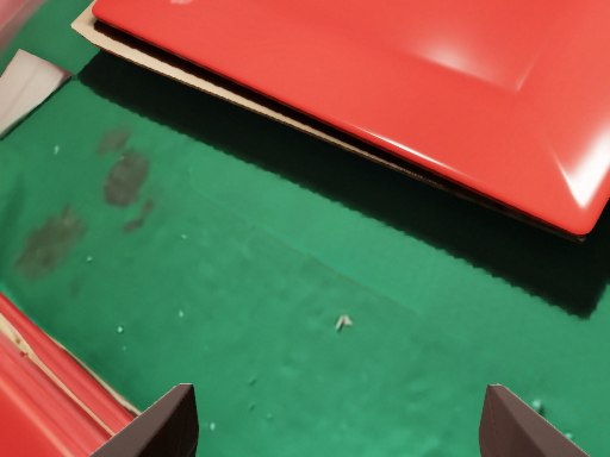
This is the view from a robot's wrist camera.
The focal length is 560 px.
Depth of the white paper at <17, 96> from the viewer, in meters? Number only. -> 0.311
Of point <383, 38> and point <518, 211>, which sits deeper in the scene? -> point <383, 38>
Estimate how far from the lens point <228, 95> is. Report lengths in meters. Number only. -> 0.253
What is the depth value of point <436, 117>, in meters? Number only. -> 0.224
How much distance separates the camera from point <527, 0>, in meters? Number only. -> 0.243
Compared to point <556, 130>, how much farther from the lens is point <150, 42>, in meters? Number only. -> 0.056
